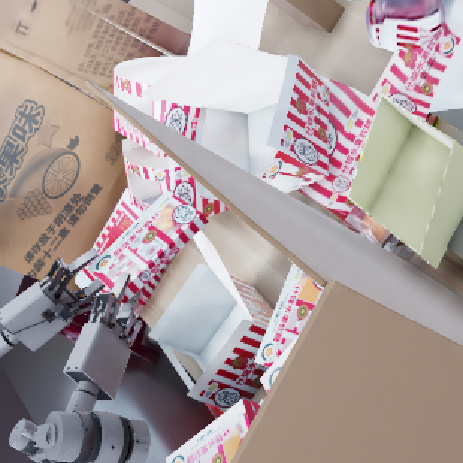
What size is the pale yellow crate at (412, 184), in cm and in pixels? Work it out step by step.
True size ~ 20.0 cm
Edge pixels: (362, 150), (462, 216)
Size in the image = sqrt((462 - 362)**2 + (216 - 150)**2) = 120 px
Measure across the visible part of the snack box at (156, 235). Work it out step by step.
True size ~ 20.3 cm
Edge pixels: (106, 287), (188, 204)
Size in the image = sqrt((188 - 106)**2 + (287 - 204)**2) = 117 px
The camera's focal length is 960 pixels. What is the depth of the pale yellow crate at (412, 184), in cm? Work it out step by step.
Distance from the camera = focal length * true size / size in the image = 960 * 20.0 / 120 = 160.0 cm
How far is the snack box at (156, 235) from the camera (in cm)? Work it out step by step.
Distance from the camera = focal length * true size / size in the image = 960 * 20.3 / 117 = 166.6 cm
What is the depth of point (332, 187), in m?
1.916
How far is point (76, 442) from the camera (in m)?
1.162
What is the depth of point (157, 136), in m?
1.212
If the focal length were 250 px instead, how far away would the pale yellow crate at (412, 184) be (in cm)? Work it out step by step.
Distance from the camera = focal length * true size / size in the image = 250 * 20.0 / 120 = 41.7 cm
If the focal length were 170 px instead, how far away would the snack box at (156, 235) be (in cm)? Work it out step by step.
Distance from the camera = focal length * true size / size in the image = 170 * 20.3 / 117 = 29.5 cm
